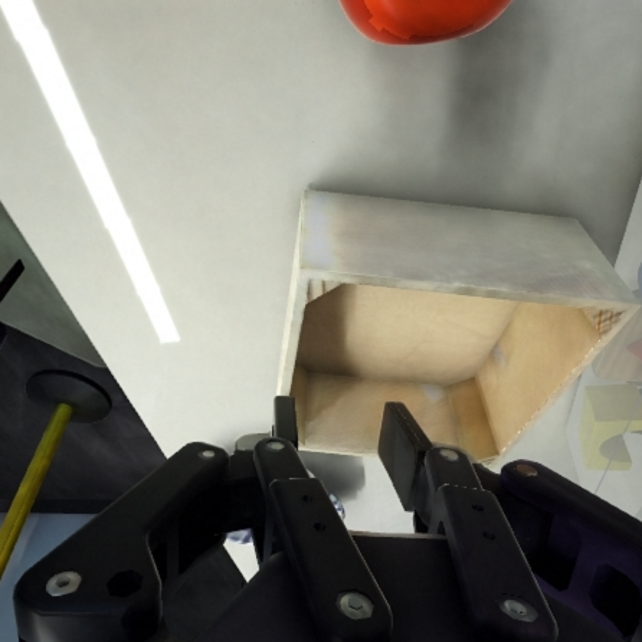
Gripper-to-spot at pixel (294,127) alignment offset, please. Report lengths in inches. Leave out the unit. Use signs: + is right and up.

-0.5, +4.4

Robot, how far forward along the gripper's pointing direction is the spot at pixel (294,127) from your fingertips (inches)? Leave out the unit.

2.3

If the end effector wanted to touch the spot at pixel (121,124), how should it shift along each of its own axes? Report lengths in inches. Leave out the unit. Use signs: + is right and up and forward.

-3.5, +4.5, +2.5

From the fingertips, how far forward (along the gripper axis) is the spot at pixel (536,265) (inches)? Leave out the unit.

1.2

